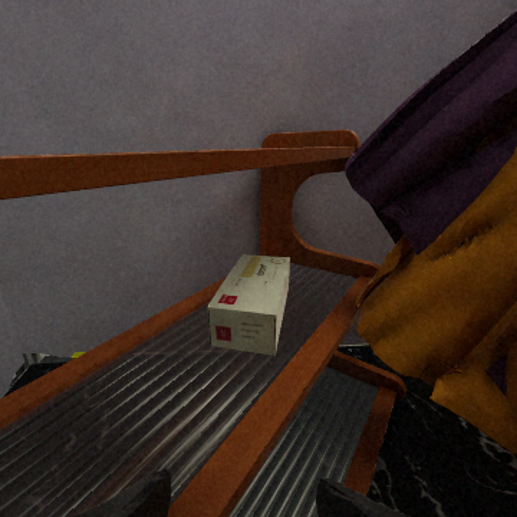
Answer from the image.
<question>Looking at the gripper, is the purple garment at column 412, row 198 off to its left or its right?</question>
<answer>right</answer>
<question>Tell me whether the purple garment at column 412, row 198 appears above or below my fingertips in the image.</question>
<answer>above</answer>
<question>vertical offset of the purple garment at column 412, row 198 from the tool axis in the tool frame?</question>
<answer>3.4 inches up</answer>
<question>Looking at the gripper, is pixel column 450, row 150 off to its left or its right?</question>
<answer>right</answer>
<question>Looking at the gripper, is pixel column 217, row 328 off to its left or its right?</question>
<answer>left</answer>
